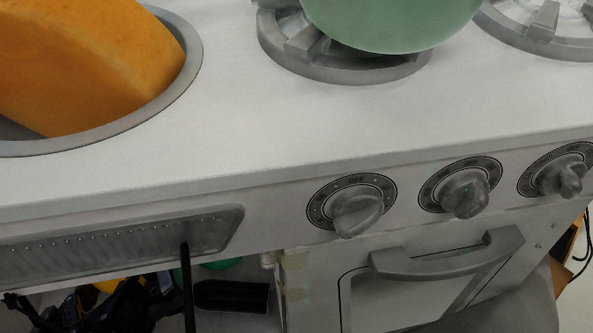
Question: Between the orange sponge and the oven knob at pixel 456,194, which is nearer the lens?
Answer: The orange sponge.

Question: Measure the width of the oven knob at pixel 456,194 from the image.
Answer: 1.3 inches.

